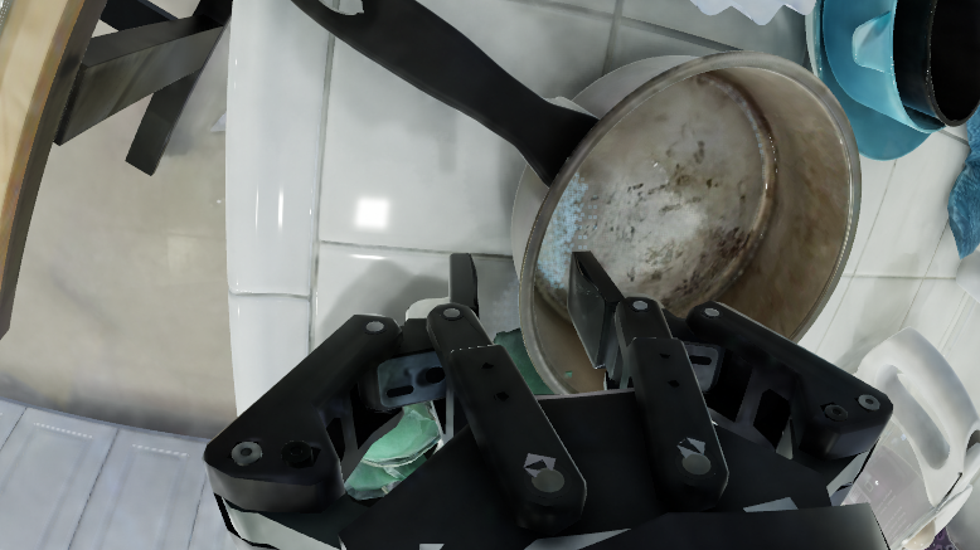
**Ignoring left-right and up-down, how far ahead of the fingers along the gripper's axis is the black cylindrical container at column 947, row 86? Answer in a sentence.**
Counting only the direction the gripper points, the black cylindrical container at column 947, row 86 is ahead of the jaw tips by 3.1 cm.

**Along the approach axis only, how far from the fingertips to the point at column 639, row 22? Answer in a sentence.**
Along the tool axis, the point at column 639, row 22 sits beyond the tool tip by 5.9 cm.

**Is 20 cm more than the distance from the fingertips to the point at column 971, row 188? (Y/N)**
N.

**In the wrist view, how should the gripper be shifted to sit in line with the black cylindrical container at column 947, row 86? Answer in a sentence.**
The gripper is lined up with the black cylindrical container at column 947, row 86 once it moves 23.7 cm right and 8.0 cm up.

**Please tell me how far I should go up or down in the gripper frame to center on the point at column 639, row 22. Answer in a sentence.**
In the tool frame, the up-or-down offset from the tool line to the point at column 639, row 22 is 8.7 cm up.

